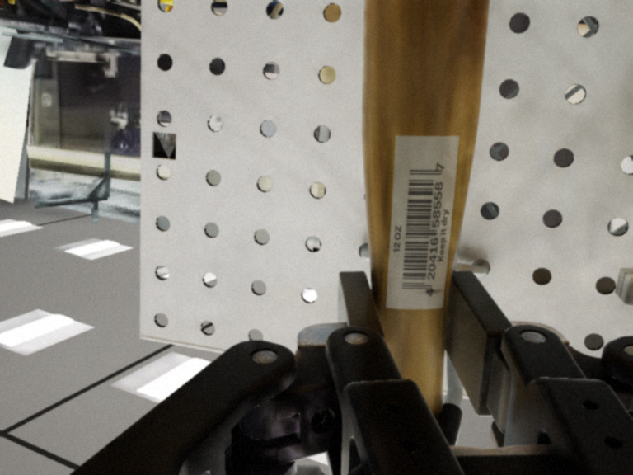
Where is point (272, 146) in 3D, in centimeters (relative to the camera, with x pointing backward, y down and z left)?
(-27.7, -4.1, 2.0)

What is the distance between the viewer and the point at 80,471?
0.085 metres

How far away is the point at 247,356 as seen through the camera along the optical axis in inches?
4.52

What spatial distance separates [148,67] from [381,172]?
0.573ft

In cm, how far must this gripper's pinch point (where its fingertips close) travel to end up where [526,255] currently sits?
11.2

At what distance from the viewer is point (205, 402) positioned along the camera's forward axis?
10.1 centimetres

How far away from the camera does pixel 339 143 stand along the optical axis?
10.60 inches

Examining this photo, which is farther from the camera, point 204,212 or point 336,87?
point 204,212

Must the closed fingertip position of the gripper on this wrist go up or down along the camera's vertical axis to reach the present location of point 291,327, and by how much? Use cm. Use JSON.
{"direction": "down", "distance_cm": 2.5}

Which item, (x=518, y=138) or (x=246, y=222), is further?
(x=246, y=222)

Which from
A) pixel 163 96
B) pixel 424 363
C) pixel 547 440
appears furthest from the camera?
pixel 163 96

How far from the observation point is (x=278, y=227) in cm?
28.5

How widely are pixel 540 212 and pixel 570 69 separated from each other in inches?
2.27

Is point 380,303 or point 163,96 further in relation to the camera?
point 163,96

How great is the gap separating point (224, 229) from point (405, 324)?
0.497ft

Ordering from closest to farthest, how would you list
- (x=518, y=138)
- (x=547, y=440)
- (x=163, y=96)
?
(x=547, y=440) → (x=518, y=138) → (x=163, y=96)

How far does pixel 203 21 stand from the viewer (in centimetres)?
27.0

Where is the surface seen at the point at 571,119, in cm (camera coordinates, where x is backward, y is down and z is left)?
(-24.4, -4.7, -10.2)

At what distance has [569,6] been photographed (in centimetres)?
23.5

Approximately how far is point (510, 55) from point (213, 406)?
0.200 meters

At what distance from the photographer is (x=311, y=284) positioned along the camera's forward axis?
0.943ft

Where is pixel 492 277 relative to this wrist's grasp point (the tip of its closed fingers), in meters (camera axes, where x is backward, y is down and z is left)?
(-0.097, -0.001, -0.052)

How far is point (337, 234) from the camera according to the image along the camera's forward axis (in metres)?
0.279

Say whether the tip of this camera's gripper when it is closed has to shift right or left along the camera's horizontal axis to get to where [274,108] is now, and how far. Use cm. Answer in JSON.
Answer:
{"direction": "left", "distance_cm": 4.3}

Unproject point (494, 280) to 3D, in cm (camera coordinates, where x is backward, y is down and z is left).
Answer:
(-26.6, 1.9, -7.8)

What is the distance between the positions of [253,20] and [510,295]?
0.163 meters

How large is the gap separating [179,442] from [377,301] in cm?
7.8
